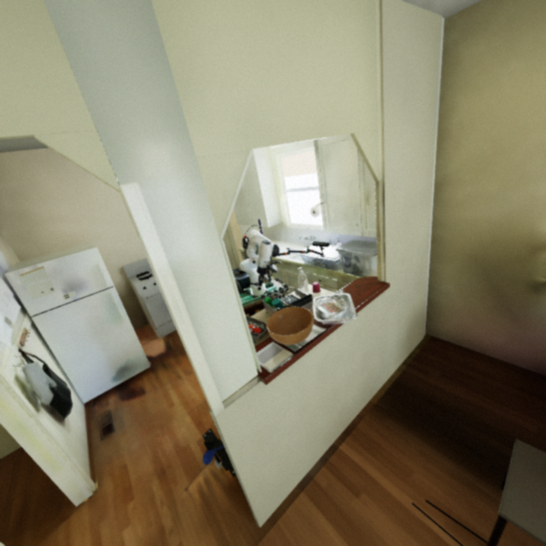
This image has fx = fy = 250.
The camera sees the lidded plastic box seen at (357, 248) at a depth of 2.43 meters.
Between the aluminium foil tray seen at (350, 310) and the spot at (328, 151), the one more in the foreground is the aluminium foil tray seen at (350, 310).
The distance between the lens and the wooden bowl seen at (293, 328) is 1.59 meters.
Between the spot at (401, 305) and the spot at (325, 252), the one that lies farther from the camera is the spot at (325, 252).
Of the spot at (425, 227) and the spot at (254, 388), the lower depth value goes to the spot at (254, 388).
